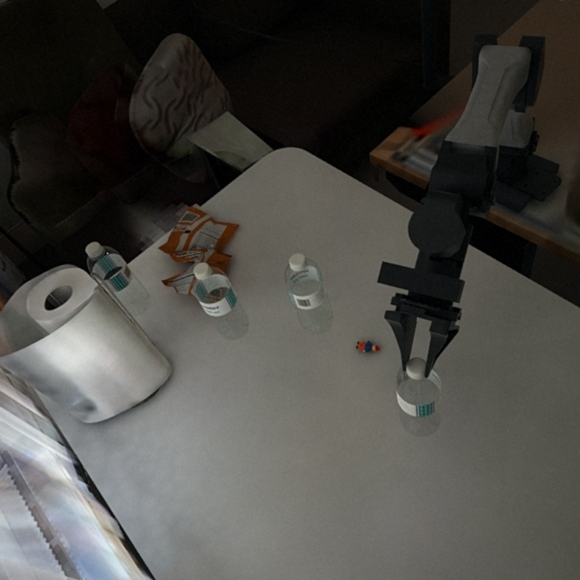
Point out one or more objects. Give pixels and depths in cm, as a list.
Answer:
- paper towel roll [57, 347]: 81.7 cm
- pillow [165, 91]: 162.3 cm
- water bottle [415, 400]: 75.7 cm

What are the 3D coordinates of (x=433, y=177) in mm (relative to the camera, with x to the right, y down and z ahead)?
(176, -137, 676)

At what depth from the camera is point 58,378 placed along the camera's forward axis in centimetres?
87.4

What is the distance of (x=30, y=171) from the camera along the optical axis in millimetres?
1792

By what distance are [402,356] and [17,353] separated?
54.7 cm

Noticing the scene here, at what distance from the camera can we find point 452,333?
73.0cm

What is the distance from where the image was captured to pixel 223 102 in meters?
1.78

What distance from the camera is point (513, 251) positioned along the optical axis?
4.076 feet

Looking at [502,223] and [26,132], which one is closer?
[502,223]

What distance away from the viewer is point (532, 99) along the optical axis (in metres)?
0.80

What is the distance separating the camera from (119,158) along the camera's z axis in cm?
183.9

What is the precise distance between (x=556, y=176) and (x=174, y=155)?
3.727 feet

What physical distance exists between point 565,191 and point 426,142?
1.084ft

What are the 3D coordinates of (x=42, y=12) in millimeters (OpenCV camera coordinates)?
(-808, -906, 1805)

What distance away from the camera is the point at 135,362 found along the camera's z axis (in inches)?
37.13

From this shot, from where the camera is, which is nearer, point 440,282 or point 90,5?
point 440,282

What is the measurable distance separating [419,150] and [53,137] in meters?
1.19

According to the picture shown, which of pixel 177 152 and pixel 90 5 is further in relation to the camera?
pixel 90 5
